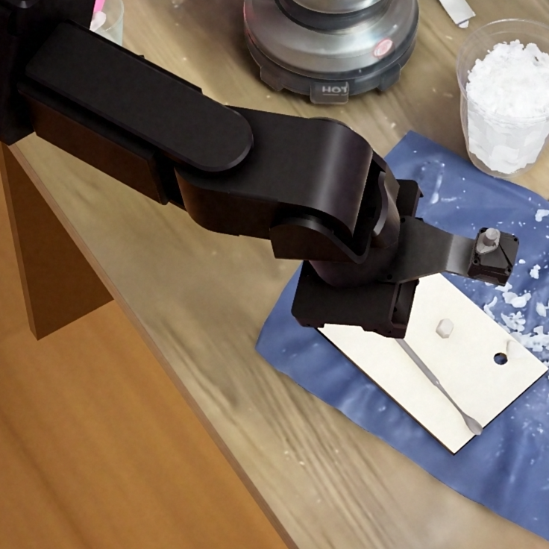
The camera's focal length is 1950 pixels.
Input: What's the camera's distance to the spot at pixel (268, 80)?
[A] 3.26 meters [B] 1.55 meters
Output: B
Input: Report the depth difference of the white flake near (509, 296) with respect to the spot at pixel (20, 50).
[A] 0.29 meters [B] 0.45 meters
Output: A
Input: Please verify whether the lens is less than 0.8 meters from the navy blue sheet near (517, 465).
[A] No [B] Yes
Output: A
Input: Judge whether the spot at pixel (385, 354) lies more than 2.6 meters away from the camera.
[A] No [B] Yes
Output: A
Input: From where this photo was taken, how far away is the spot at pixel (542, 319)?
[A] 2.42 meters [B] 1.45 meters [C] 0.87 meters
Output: B
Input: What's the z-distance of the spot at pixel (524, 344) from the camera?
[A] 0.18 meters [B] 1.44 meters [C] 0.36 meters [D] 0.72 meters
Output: B
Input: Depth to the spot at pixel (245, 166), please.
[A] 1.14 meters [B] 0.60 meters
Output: A
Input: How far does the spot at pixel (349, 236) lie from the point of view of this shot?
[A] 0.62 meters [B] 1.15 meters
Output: B
